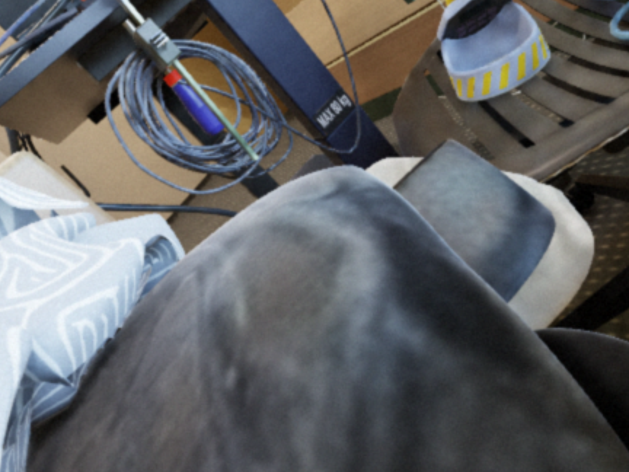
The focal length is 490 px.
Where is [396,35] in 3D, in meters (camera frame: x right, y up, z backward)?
(0.282, 0.672, -1.628)

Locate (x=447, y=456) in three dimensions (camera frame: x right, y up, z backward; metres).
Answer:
(0.026, -0.044, -0.093)

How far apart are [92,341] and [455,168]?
0.488 ft

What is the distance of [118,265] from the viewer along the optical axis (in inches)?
8.02

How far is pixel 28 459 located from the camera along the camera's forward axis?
190 mm

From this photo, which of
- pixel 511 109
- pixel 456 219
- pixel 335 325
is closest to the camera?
pixel 335 325

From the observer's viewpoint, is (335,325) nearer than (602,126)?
Yes

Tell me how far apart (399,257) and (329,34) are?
1827mm

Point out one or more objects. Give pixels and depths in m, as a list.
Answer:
- white ringed gadget [481,45]: 0.457 m
- crumpled patterned cloth [2,328]: 0.166 m
- cable [22,19]: 0.642 m

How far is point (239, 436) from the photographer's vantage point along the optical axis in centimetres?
11.8

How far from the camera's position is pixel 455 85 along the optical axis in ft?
1.426

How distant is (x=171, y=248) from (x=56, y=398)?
122 mm

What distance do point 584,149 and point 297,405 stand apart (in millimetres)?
227

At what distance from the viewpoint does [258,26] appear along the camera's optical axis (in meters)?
0.628

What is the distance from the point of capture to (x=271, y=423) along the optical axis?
0.371 ft

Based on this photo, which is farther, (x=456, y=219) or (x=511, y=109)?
(x=511, y=109)

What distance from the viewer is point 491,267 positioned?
6.14 inches

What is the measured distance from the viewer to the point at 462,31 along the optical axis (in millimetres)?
442
